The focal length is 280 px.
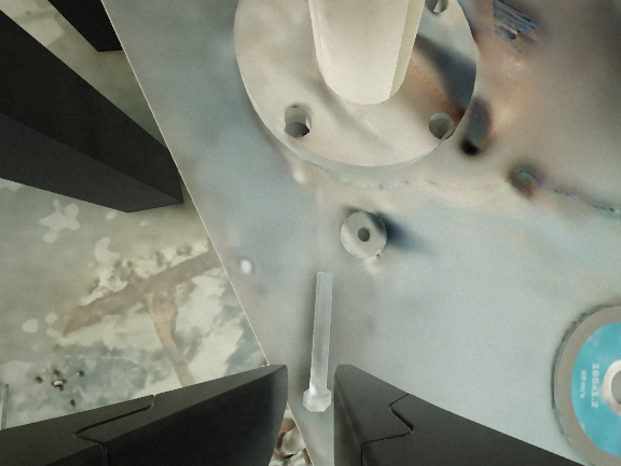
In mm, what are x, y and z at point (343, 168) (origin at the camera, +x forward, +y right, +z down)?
(110, 15, -26)

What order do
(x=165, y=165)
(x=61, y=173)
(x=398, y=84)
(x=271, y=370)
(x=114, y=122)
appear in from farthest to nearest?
(x=165, y=165)
(x=114, y=122)
(x=61, y=173)
(x=398, y=84)
(x=271, y=370)

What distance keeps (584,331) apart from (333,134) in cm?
14.0

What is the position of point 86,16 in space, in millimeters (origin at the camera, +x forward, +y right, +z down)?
(771, -518, -523)

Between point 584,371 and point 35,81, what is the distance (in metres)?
0.615

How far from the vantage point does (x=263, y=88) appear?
106 mm

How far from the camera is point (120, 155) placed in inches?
22.72

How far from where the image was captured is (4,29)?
1.291 ft

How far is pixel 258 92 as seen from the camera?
0.106 metres

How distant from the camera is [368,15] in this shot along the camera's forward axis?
0.070 meters

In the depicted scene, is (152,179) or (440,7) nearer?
(440,7)

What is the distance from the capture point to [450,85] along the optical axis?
10.8 centimetres

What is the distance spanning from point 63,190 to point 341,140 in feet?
2.238

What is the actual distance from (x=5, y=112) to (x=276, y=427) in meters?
0.474

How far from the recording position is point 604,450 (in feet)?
0.336

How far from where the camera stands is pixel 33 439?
30 millimetres

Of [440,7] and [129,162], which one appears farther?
[129,162]

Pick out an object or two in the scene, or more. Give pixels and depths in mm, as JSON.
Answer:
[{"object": "washer", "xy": [357, 249], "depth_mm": 108}, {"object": "cutting disc", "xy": [616, 343], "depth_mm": 107}, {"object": "bolt", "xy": [322, 309], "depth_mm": 103}]
